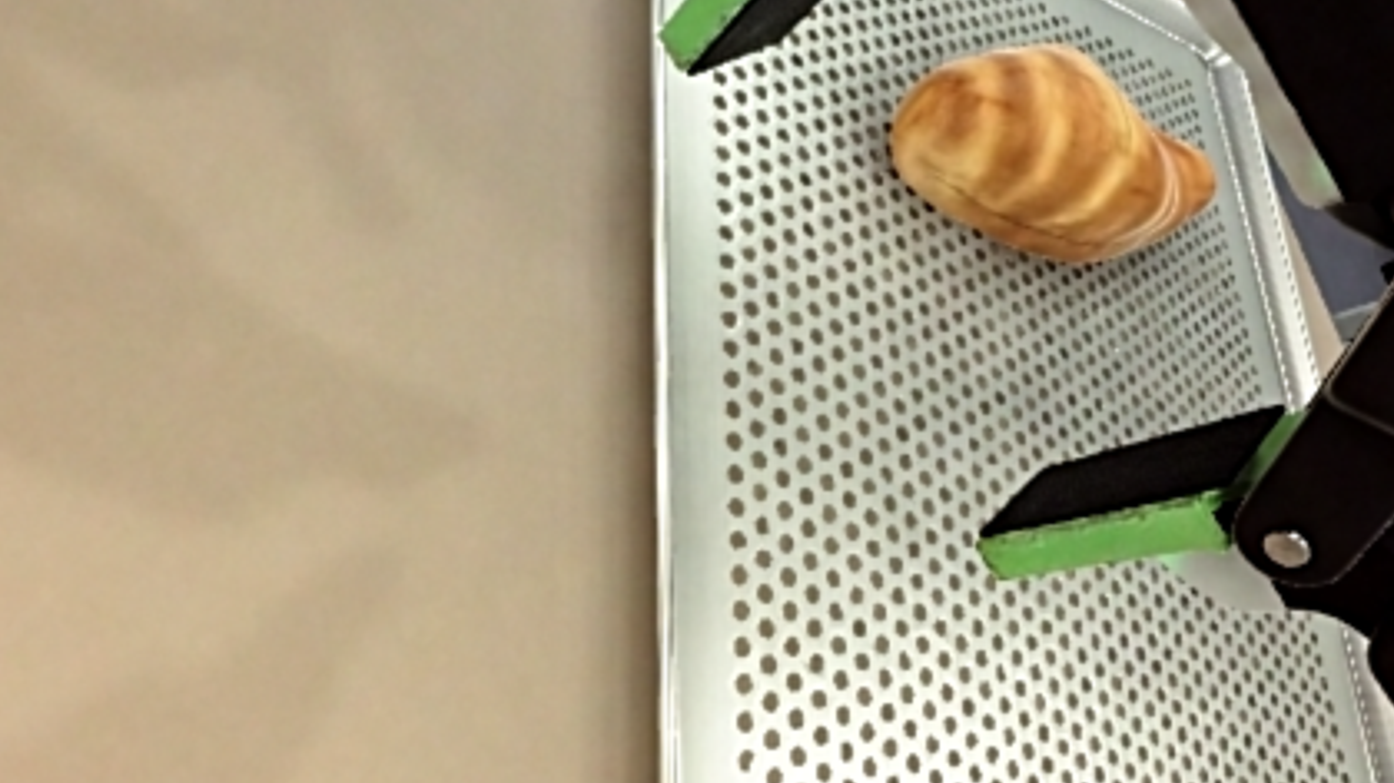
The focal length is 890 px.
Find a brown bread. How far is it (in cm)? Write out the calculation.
Pixel: (967, 124)
Opposite edges: (985, 231), (1112, 83)
Size in the image = sqrt((1112 - 985)^2 + (231 - 83)^2) = 195 px
Actual size: about 6.0 cm
Distance from the camera = focal length * actual size / size in the image = 890 * 6.0 / 195 = 27.4 cm
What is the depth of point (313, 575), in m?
0.164
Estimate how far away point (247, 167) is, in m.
0.178
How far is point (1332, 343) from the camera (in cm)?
41.2
